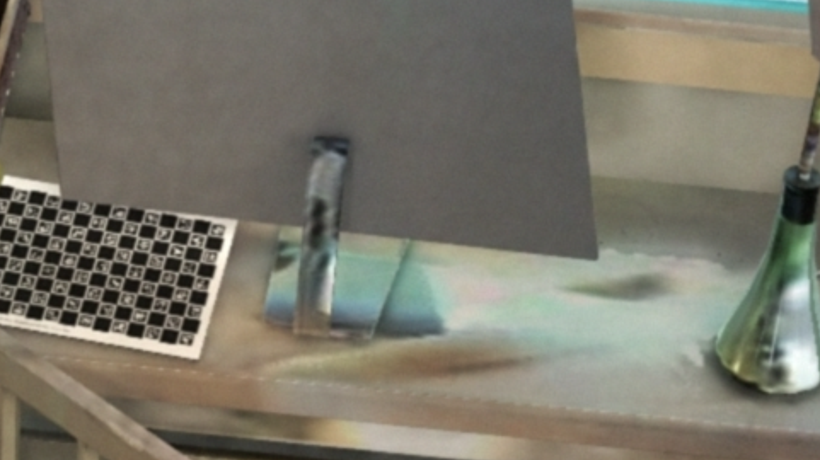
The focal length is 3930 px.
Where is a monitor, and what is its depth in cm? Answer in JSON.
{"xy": [406, 65], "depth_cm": 441.6}
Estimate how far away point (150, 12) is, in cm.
441.4
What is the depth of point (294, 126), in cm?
447.8
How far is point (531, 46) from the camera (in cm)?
438.4
